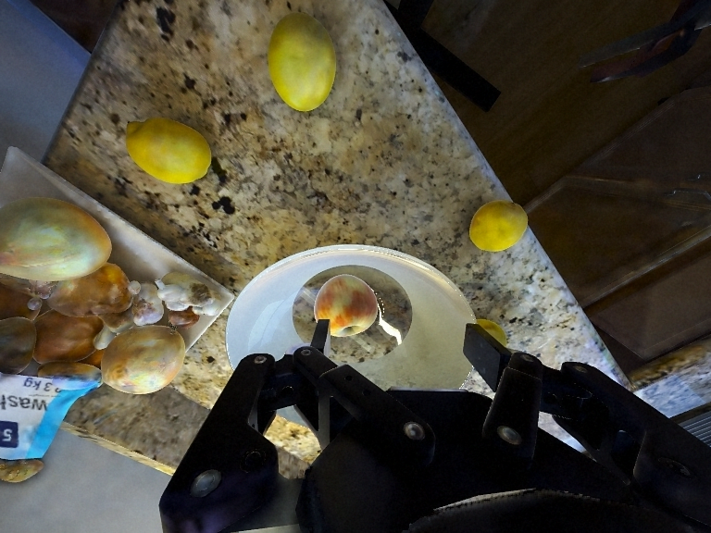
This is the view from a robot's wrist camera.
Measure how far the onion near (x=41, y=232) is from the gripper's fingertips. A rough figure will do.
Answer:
approximately 14 in
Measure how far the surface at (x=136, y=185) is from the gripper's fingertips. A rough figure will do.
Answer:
approximately 14 in
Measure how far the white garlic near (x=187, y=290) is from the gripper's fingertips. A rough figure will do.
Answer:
approximately 11 in
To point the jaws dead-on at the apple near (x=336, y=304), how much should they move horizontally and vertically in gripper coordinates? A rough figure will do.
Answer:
left: 2 in, then down: 1 in
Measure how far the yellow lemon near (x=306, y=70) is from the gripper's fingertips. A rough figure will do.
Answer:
approximately 9 in
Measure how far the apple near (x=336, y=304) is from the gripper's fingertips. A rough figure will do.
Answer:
approximately 5 in
